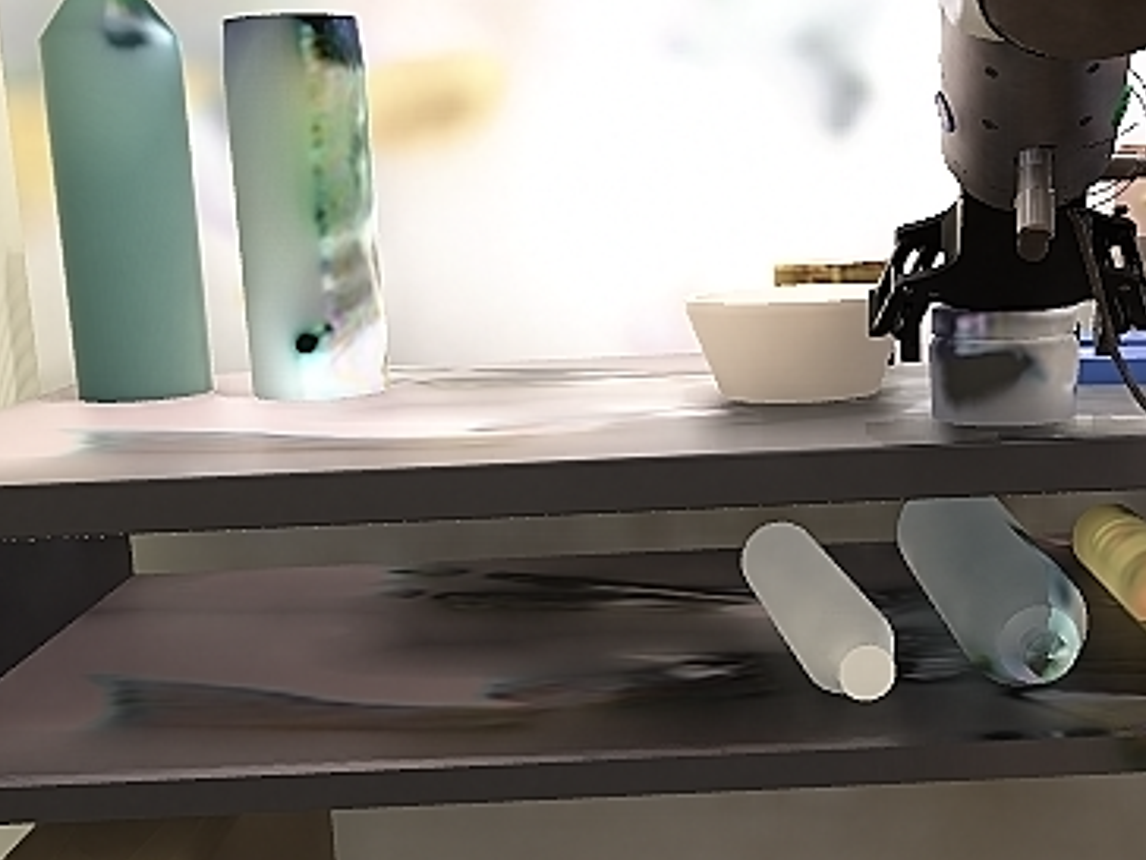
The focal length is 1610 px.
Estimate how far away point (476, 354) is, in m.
0.983
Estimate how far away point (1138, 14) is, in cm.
41.1
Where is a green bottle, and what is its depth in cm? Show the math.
Location: (130, 155)
Edges: (54, 183), (191, 169)
Span in the image = sqrt((191 - 54)^2 + (183 - 169)^2) = 138 px
Actual span ≈ 6.9 cm
Distance from the camera = focal length * actual span / span in the image = 1610 * 6.9 / 138 = 80.5 cm
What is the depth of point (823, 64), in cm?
94.6
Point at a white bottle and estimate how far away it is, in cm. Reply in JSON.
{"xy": [772, 562], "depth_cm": 80.2}
